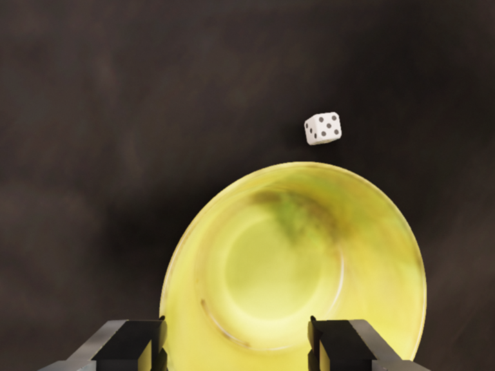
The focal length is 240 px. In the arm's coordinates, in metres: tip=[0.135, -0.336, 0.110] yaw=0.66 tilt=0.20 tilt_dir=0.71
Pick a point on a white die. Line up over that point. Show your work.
White die: at (320, 128)
Going straight down, the gripper lands at: (217, 264)
Gap right in the image ~ 0.058 m
Gap up in the image ~ 0.079 m
Image right, in the arm's axes = (cos(yaw), sin(yaw)) = (cos(0.66), sin(0.66)) = (0.790, 0.613)
Image up, in the arm's axes = (-sin(yaw), cos(yaw)) = (-0.613, 0.790)
Move = gap right * image right + gap up * image up = 0.058 * (0.790, 0.613) + 0.079 * (-0.613, 0.790) = (-0.003, 0.098) m
Goal = tip + move = (0.135, -0.336) + (-0.003, 0.098) = (0.132, -0.238) m
Distance to move = sqrt((-0.003)**2 + 0.098**2) = 0.098 m
Already lined up (within 0.02 m)? 0.098 >= 0.02, so no
